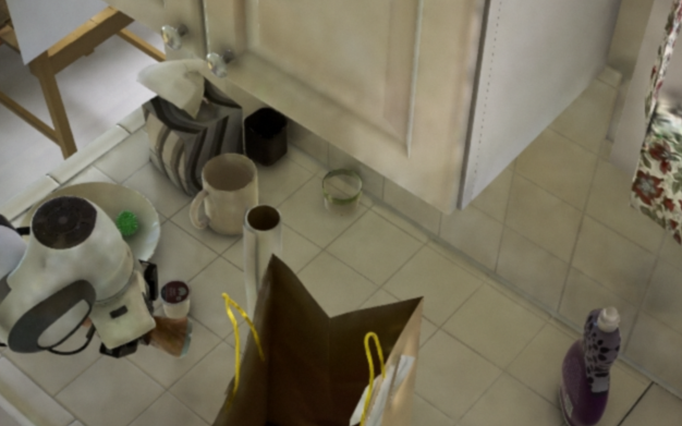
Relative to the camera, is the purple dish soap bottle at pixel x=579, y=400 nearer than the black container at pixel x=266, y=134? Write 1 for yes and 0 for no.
1

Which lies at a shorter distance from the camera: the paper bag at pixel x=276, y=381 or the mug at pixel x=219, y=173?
Between the paper bag at pixel x=276, y=381 and the mug at pixel x=219, y=173, the one that comes first in depth is the paper bag.

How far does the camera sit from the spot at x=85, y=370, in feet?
The range from the camera to the spot at x=85, y=370 is 5.4 ft.

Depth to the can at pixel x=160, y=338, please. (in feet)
From the lens, the can at pixel x=160, y=338 is about 5.1 ft away.

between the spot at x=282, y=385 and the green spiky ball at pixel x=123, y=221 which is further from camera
In this photo, of the spot at x=282, y=385 and the green spiky ball at pixel x=123, y=221, the more distant one is the green spiky ball at pixel x=123, y=221.

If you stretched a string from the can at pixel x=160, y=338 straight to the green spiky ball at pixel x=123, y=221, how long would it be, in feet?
The actual distance between the can at pixel x=160, y=338 and the green spiky ball at pixel x=123, y=221 is close to 1.0 ft.

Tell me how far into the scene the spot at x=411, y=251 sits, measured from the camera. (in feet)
The distance from the camera to the spot at x=411, y=251 is 5.9 ft.

